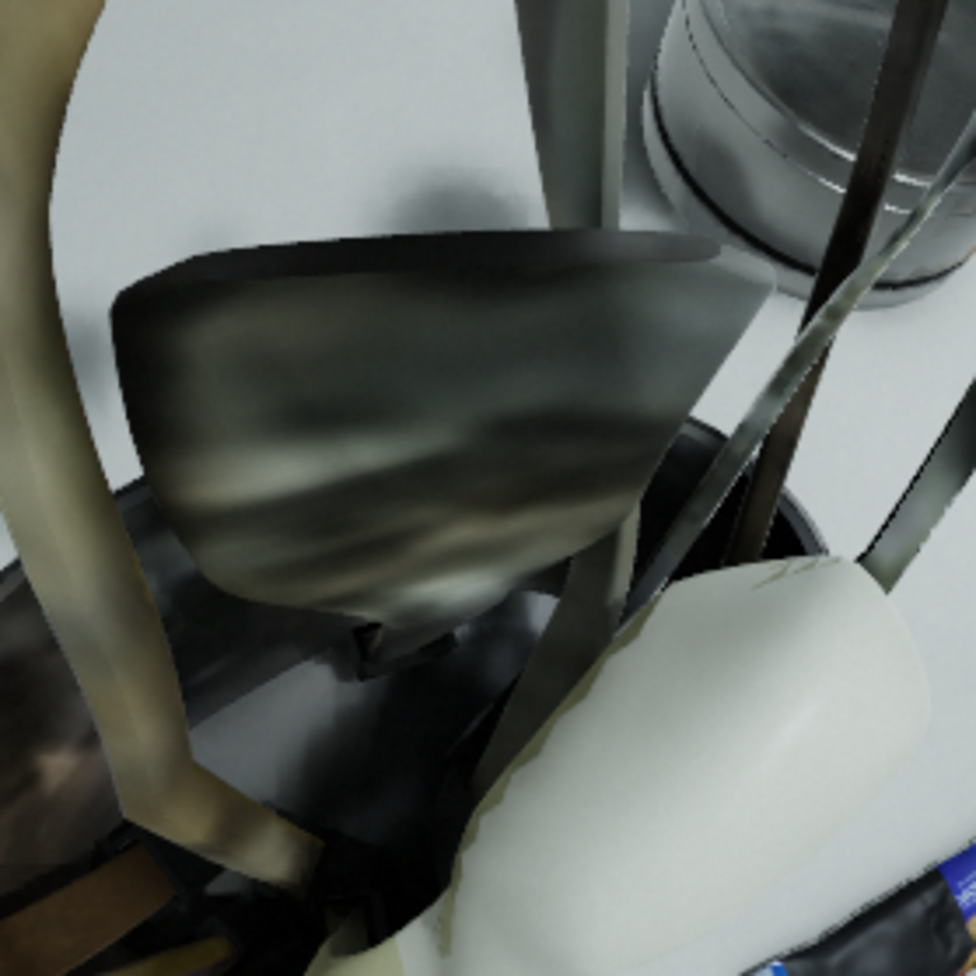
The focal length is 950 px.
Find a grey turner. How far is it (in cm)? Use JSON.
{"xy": [376, 501], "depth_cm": 14.1}
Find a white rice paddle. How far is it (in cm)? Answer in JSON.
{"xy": [746, 718], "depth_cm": 10.3}
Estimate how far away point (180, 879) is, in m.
0.237
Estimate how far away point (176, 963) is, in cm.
20.6
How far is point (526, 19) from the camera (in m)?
0.125
